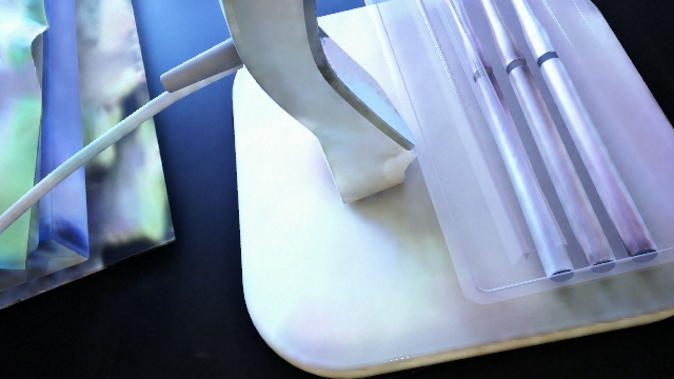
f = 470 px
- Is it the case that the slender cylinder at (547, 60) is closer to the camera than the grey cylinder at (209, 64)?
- No
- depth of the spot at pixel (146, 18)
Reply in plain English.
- The camera sees the spot at pixel (146, 18) at a depth of 11.0 inches.
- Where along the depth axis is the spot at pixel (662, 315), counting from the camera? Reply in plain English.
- Relative to the camera, the spot at pixel (662, 315) sits at a depth of 6.1 inches.
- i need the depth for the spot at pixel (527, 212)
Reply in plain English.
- The estimated depth of the spot at pixel (527, 212) from the camera is 6.6 inches.
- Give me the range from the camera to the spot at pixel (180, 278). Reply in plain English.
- From the viewpoint of this photo, the spot at pixel (180, 278) is 7.8 inches away.
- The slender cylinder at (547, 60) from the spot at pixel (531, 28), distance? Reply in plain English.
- A straight line from the slender cylinder at (547, 60) to the spot at pixel (531, 28) would be 0.7 inches long.
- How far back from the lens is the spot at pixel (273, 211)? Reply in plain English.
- In this image, the depth of the spot at pixel (273, 211) is roughly 7.6 inches.
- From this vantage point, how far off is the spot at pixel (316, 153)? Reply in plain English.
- Along the camera's viewing axis, the spot at pixel (316, 153) is 8.0 inches out.
